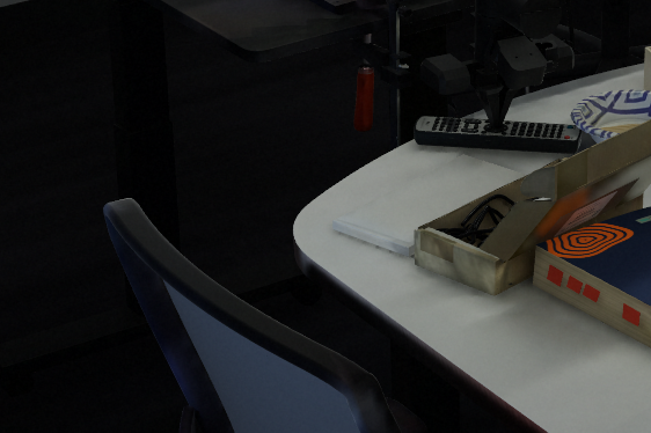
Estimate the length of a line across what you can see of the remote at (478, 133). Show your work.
Actual size ≈ 20.6 cm
Endpoints: (413, 129), (581, 140)
Apparent size = √((581 − 413)² + (140 − 129)²) = 168 px
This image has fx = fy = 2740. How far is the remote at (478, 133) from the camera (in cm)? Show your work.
Depth = focal length × actual size ÷ apparent size = 2740 × 20.6 ÷ 168 = 336.0 cm
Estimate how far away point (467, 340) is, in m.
2.91
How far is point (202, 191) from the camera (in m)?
5.04
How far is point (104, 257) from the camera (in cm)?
478.9
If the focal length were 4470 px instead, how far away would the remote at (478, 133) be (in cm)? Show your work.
Depth = focal length × actual size ÷ apparent size = 4470 × 20.6 ÷ 168 = 548.1 cm
